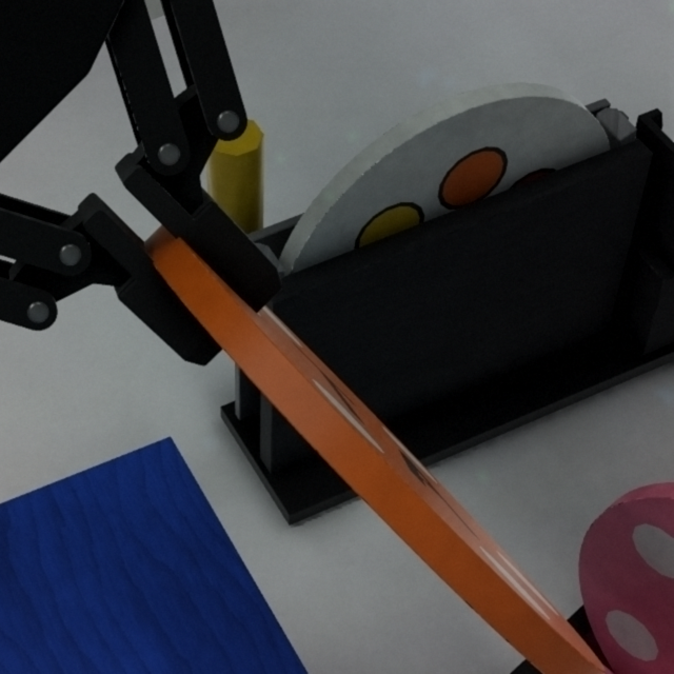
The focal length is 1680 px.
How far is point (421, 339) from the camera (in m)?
0.47
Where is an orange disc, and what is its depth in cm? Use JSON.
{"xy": [376, 448], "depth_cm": 24.2}
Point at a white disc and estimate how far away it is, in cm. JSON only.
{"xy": [384, 193], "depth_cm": 43.0}
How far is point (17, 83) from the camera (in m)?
0.26
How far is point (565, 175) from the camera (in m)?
0.45
